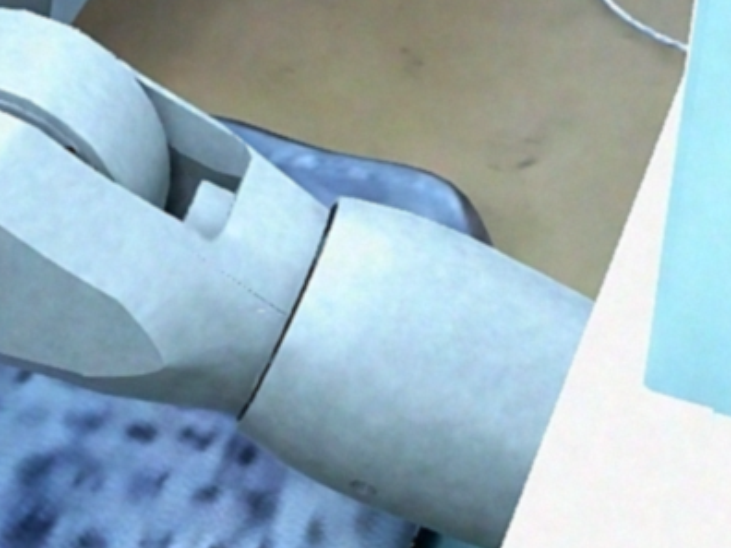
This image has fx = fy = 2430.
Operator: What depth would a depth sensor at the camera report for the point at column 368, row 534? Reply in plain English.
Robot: The distance between the lens and the point at column 368, row 534 is 103.8 cm.
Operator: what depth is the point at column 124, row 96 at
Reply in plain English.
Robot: The z-distance from the camera to the point at column 124, row 96 is 87.0 cm.
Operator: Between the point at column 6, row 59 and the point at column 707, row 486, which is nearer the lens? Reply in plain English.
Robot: The point at column 707, row 486 and the point at column 6, row 59 differ in depth, and the closer of them is the point at column 707, row 486.
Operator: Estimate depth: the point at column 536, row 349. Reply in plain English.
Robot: The point at column 536, row 349 is at a depth of 85.9 cm.
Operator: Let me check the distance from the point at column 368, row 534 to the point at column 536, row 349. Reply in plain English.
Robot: Straight-line distance, the point at column 368, row 534 to the point at column 536, row 349: 20.7 cm.
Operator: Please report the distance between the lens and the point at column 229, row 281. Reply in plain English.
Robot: The camera depth at the point at column 229, row 281 is 84.7 cm.
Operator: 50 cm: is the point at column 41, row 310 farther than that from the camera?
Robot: yep
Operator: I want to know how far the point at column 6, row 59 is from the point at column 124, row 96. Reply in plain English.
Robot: distance from the point at column 6, row 59 to the point at column 124, row 96 is roughly 4.7 cm
